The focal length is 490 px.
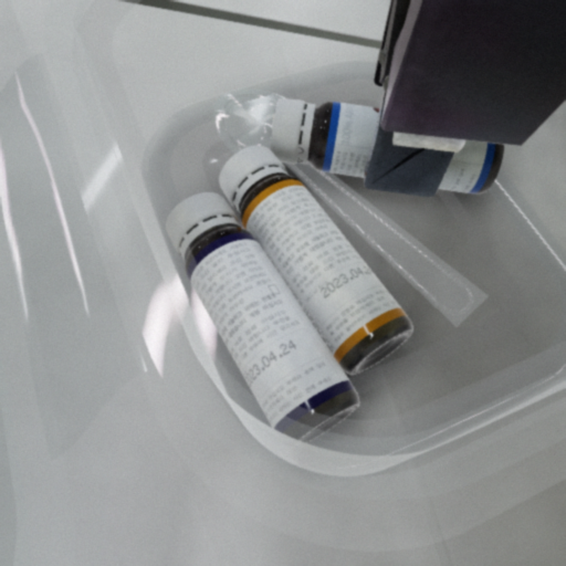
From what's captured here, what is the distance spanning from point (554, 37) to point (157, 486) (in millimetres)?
133

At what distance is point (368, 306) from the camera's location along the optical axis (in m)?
0.134

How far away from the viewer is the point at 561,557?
13.0 cm

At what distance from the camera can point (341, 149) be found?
0.545 feet

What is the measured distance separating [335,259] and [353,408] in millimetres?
41

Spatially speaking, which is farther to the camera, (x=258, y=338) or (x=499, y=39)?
(x=258, y=338)

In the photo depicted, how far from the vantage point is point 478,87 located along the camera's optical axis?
76mm

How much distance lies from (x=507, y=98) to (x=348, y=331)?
0.072 metres

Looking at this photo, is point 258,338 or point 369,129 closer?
point 258,338

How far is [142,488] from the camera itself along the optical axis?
135 millimetres

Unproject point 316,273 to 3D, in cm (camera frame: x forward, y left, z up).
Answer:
(14.0, -1.0, 0.3)

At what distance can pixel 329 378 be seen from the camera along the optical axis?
0.125 m

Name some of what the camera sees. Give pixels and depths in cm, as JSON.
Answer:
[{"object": "clear plastic strip", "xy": [333, 192], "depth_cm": 17.8}]

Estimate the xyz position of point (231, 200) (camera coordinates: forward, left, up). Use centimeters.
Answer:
(16.4, 1.7, 2.7)

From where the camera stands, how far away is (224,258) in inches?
5.49

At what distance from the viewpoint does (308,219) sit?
0.147 meters

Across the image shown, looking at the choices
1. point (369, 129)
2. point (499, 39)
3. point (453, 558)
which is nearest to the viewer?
point (499, 39)
